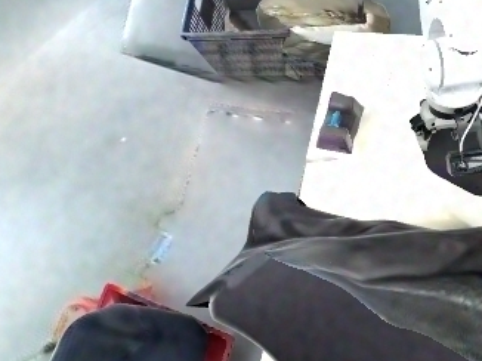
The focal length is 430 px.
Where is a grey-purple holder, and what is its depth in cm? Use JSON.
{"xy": [349, 117], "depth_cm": 96.0}
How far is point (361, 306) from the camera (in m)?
0.647
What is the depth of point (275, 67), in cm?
179.9
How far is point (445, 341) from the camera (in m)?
0.597
